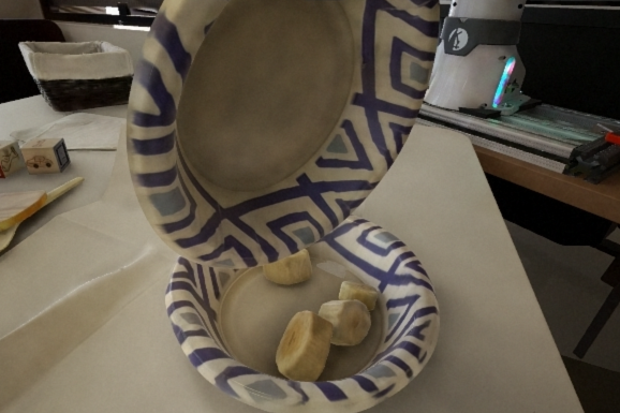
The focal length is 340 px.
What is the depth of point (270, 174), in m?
0.187
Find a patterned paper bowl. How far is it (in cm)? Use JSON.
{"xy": [219, 134], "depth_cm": 15.1}
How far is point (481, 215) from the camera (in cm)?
33.2
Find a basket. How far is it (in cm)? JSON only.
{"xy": [75, 88], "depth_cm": 54.2}
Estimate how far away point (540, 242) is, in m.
1.509
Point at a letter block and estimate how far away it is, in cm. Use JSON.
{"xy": [42, 152], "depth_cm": 35.3}
